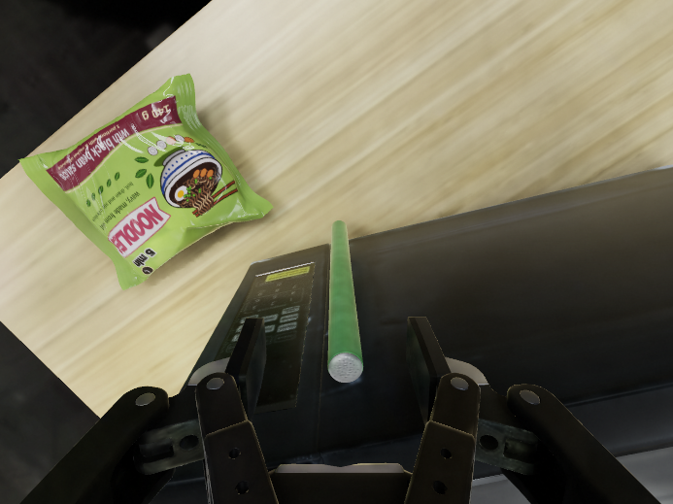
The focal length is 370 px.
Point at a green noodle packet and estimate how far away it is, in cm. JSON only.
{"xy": [157, 194], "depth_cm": 32.4}
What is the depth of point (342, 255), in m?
0.258
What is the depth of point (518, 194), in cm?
37.9
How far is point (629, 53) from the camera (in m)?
0.347
